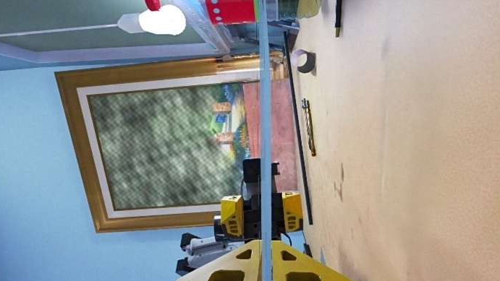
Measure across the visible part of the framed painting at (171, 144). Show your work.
Actual span: about 92.5 cm
Endpoints: (75, 154), (248, 137)
Span in pixels = sqrt((248 - 75)^2 + (154 - 137)^2) = 174 px
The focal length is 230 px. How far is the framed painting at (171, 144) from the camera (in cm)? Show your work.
Distance = focal length * actual span / span in pixels = 230 * 92.5 / 174 = 122.3 cm
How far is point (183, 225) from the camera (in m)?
1.270
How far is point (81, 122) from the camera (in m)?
1.182
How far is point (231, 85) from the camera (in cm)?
113.9
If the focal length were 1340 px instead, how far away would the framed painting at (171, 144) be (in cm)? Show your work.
Distance = focal length * actual span / span in pixels = 1340 * 92.5 / 174 = 712.4 cm
